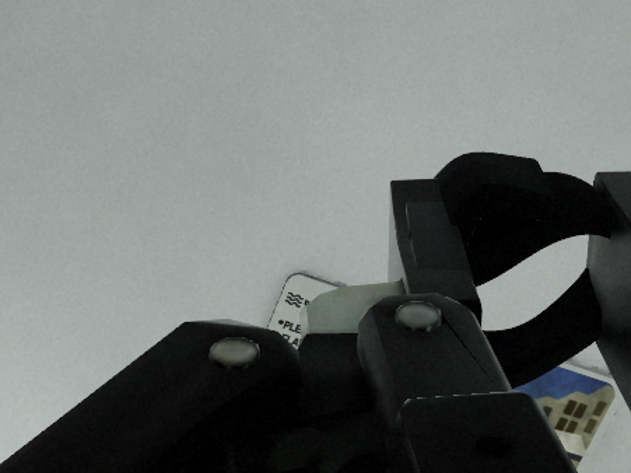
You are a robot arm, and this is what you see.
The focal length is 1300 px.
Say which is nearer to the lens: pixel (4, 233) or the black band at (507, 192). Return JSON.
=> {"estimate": "black band at (507, 192)"}
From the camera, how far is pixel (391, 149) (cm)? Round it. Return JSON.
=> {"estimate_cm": 28}
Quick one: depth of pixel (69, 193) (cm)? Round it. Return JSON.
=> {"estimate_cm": 28}
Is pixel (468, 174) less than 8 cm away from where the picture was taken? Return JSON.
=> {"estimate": false}
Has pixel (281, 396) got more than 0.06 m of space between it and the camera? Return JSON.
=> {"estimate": true}
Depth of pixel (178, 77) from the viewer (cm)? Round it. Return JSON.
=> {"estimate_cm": 27}
